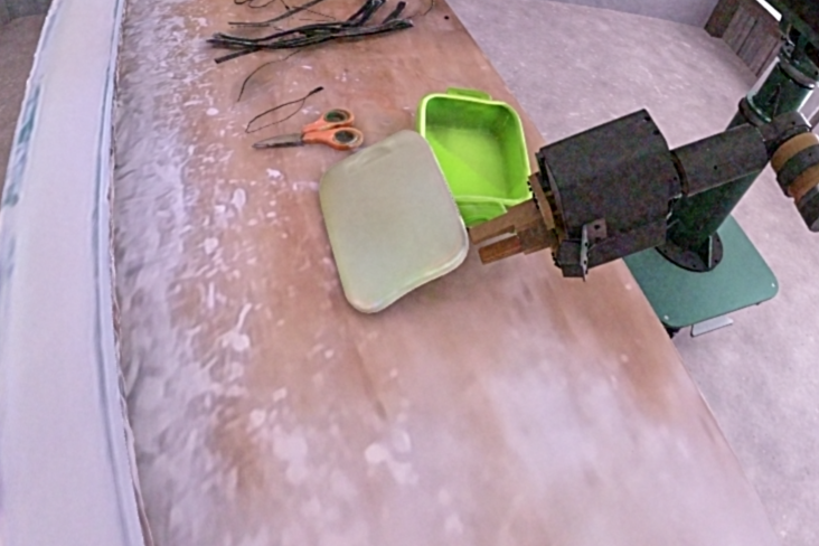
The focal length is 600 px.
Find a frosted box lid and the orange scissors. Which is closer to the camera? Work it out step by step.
Frosted box lid: pixel (385, 200), depth ~ 52.3 cm
Orange scissors: pixel (327, 131), depth ~ 60.2 cm
Comparison: 52.3 < 60.2
Closer: frosted box lid
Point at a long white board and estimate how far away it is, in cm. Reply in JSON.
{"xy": [56, 499], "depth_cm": 30.5}
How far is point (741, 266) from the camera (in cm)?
153.3
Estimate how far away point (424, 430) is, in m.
0.452
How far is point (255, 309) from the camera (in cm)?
47.3
